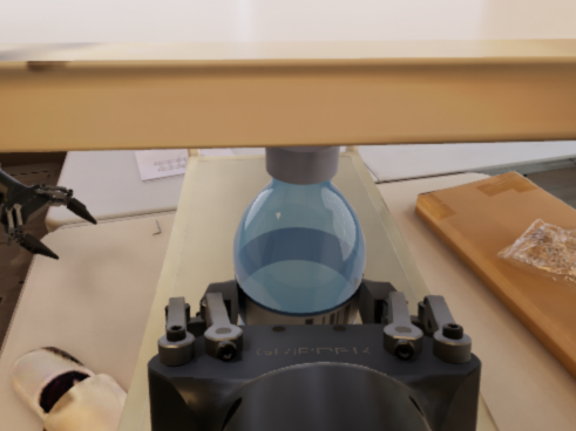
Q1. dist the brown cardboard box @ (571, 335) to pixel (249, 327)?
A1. Somewhere around 29.5 in.

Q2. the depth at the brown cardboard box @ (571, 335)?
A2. The depth is 27.1 in.

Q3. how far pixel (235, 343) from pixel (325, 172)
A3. About 3.0 in.

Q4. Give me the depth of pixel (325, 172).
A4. I'd estimate 6.4 in.

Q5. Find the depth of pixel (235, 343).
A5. 4.6 in from the camera.

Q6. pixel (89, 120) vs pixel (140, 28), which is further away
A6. Pixel (140, 28).

